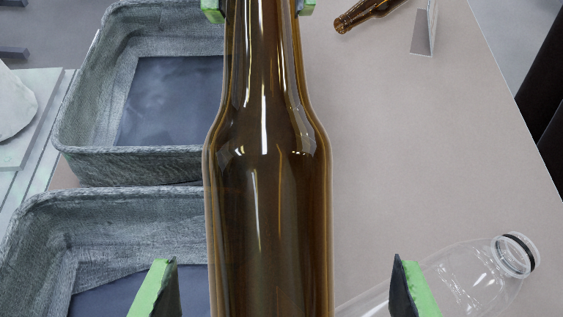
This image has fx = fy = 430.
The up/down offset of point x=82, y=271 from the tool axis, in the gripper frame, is 17.3 cm down.
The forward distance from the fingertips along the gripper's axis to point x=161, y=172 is 30.7 cm.
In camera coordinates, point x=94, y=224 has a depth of 42.9 cm.
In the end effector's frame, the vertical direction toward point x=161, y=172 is down.
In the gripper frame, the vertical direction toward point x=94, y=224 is down.
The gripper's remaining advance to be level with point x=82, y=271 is 22.8 cm.
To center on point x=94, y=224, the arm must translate left.
